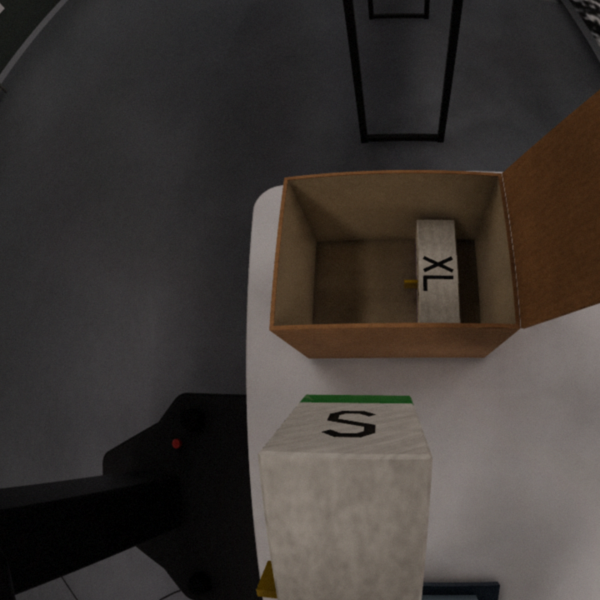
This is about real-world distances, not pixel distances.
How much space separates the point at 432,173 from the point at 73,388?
1.735 meters

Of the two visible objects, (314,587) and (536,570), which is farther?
(536,570)

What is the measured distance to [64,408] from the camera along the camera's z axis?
4.993 feet

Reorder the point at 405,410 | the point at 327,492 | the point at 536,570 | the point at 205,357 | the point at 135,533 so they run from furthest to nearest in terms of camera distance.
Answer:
1. the point at 205,357
2. the point at 135,533
3. the point at 536,570
4. the point at 405,410
5. the point at 327,492

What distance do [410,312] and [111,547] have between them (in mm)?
770

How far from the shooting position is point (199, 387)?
1.363m

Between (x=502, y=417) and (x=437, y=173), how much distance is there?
29.2cm

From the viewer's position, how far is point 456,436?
0.404 m

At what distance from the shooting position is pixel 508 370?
0.411 m

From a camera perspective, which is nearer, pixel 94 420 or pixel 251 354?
pixel 251 354

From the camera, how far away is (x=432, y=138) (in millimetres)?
1452

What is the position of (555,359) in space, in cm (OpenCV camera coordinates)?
(31.7, 6.4, 39.9)

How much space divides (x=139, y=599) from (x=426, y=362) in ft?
5.231

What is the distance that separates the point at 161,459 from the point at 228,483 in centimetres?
22.7

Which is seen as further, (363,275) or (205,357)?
(205,357)

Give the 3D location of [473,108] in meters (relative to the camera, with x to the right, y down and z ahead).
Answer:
(0.725, -0.918, 1.496)

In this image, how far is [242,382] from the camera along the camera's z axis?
1.327 m

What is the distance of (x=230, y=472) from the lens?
0.928 m

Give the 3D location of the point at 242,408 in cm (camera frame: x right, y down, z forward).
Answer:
(-15.5, 27.7, 97.2)

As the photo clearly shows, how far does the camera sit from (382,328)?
12.60 inches

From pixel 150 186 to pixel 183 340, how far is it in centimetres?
84.6

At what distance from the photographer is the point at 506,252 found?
32.0cm

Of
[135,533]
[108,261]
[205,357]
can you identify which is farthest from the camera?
[108,261]
